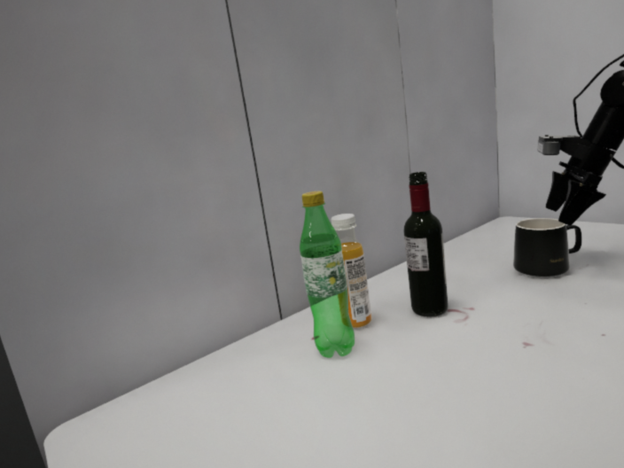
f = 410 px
The depth of pixel <255, 337> exceeds that of pixel <219, 404> by 16.9 centimetres.
The distance between the lens and pixel <621, 465> is 37.4 centimetres.
The camera is separated from the black mug at <534, 258> by 76.7 centimetres.
Along the camera's viewing axis, the wine bottle at <422, 238> is 65.1 centimetres out.
Pixel <266, 215> appears at a camera distance of 72.4 centimetres.
